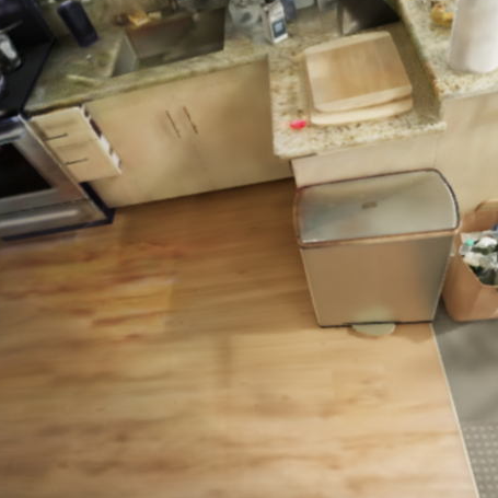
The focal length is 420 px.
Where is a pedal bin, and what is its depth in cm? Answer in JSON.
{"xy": [362, 232], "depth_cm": 129.6}
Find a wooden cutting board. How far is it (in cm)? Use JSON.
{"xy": [368, 81], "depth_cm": 134.7}
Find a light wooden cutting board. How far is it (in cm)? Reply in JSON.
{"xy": [406, 106], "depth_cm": 126.3}
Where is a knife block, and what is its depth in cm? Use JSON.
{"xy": [372, 10], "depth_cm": 150.5}
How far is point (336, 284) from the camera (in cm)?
152.2
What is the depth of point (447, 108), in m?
1.198
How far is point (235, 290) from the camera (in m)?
2.072
